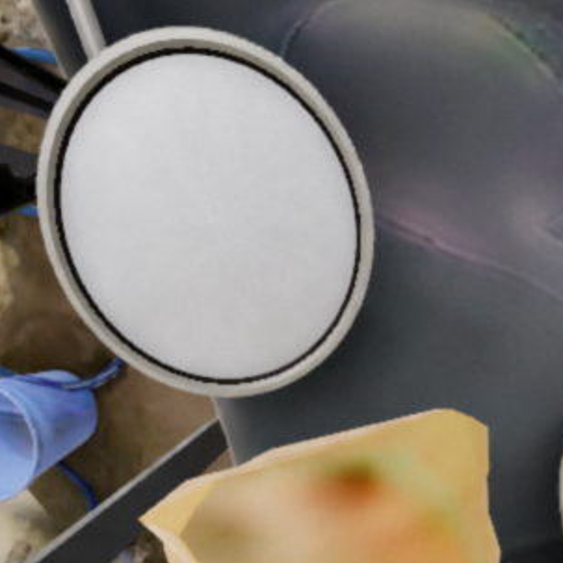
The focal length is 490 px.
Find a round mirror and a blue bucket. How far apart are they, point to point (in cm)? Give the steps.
Round mirror: at (197, 283), depth ≈ 16.4 cm
Blue bucket: at (34, 411), depth ≈ 98.0 cm
Offset across the image ≈ 56.2 cm
Depth offset = 98.0 − 16.4 = 81.6 cm
Straight-line distance = √(offset across the image² + depth offset²) = √(56.2² + 81.6²) = 99.1 cm
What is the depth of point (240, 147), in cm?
15.3
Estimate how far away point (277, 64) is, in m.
0.145
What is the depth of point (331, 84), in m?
0.240
